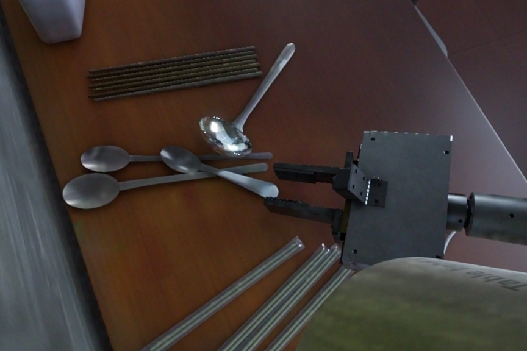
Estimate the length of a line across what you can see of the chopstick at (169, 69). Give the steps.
Physical size ≈ 22.3 cm
Edges: (90, 81), (257, 56)
Size in pixels = √((257 - 90)² + (81 - 56)²) = 169 px
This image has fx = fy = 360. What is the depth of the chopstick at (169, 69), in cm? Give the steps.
Depth = focal length · physical size / size in pixels = 360 · 22.3 / 169 = 47.5 cm
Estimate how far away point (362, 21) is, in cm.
55.7
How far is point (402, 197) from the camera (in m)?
0.34
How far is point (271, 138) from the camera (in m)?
0.47
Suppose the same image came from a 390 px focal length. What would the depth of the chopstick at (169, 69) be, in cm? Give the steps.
Depth = focal length · physical size / size in pixels = 390 · 22.3 / 169 = 51.5 cm
